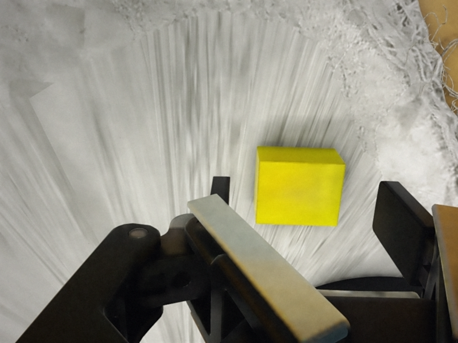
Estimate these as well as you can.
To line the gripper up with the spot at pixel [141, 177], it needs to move 7.1 cm left.
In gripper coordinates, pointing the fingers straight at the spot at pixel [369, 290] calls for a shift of 3.9 cm right and 5.9 cm down.
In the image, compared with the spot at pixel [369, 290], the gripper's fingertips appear higher.
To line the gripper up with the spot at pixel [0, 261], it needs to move 14.7 cm left.
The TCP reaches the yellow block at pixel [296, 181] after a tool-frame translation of 0.2 cm left, 0.4 cm up and 0.7 cm forward.
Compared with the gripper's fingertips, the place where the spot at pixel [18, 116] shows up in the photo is higher.
